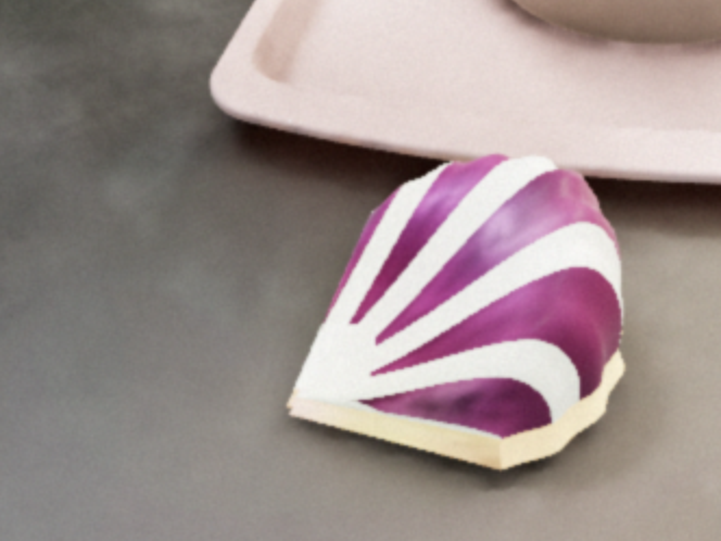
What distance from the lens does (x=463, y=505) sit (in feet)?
0.434

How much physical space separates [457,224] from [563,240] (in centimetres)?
1.9

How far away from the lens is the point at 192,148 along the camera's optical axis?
19.9cm

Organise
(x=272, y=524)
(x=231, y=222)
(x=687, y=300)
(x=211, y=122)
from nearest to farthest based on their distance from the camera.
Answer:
1. (x=272, y=524)
2. (x=687, y=300)
3. (x=231, y=222)
4. (x=211, y=122)

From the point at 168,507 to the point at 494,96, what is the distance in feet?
0.388

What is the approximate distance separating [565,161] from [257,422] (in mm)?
76

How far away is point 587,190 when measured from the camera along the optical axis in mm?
139

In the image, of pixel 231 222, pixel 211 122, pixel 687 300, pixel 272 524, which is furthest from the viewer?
pixel 211 122

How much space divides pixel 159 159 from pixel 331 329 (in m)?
0.072

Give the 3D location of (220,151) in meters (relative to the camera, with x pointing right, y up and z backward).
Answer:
(-0.031, 0.026, -0.198)

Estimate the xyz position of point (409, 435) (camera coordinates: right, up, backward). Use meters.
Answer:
(0.007, -0.025, -0.137)

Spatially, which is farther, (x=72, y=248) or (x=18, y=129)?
(x=18, y=129)

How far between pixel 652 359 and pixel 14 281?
11.8cm

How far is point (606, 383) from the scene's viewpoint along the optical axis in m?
0.142

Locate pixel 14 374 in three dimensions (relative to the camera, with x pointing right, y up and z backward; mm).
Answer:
(-60, -18, -154)

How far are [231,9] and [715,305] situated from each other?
15.1 centimetres

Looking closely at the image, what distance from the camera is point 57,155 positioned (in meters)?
0.200

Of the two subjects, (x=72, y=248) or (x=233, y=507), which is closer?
(x=233, y=507)

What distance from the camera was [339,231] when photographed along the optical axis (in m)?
0.177

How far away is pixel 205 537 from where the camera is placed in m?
0.130

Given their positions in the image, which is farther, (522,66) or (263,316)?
(522,66)

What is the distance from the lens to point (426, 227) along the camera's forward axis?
147 millimetres

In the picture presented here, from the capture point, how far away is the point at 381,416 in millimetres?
137
